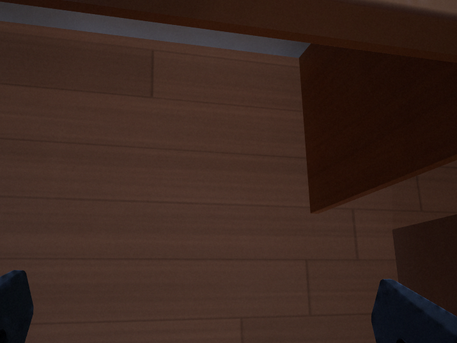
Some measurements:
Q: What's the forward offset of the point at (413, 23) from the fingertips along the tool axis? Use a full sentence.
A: The approach depth from the fingertips to the point at (413, 23) is about 19.7 cm.
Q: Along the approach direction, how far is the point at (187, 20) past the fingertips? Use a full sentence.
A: To be level with the point at (187, 20), the gripper must still advance 25.0 cm.
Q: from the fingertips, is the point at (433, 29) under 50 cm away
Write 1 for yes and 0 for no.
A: 1
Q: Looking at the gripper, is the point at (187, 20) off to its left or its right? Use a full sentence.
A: For alignment with the point at (187, 20), the direction of travel is left.
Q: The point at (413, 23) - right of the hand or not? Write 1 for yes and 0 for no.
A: 1
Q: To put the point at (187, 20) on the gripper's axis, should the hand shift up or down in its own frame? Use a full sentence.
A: To aim directly at the point at (187, 20), the end effector must shift, in its own frame, up.
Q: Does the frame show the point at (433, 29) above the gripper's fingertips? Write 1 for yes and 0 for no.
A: 1.
